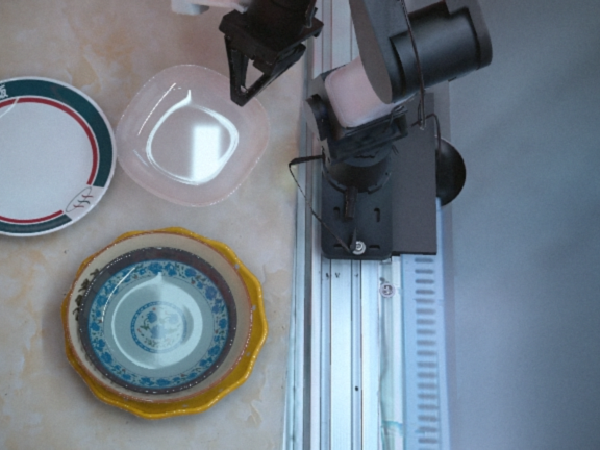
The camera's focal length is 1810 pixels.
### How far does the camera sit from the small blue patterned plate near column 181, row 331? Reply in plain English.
The distance between the lens and the small blue patterned plate near column 181, row 331 is 1.72 m.

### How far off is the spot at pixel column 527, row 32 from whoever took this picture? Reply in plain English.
The depth of the spot at pixel column 527, row 32 is 1.91 m.

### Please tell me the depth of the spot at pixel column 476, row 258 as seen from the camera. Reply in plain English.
The distance between the camera and the spot at pixel column 476, row 258 comes out to 1.79 m.

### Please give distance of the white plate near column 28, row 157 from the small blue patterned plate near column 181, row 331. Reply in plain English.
The estimated distance from the small blue patterned plate near column 181, row 331 to the white plate near column 28, row 157 is 0.25 m.

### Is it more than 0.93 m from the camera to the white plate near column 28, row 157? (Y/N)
Y

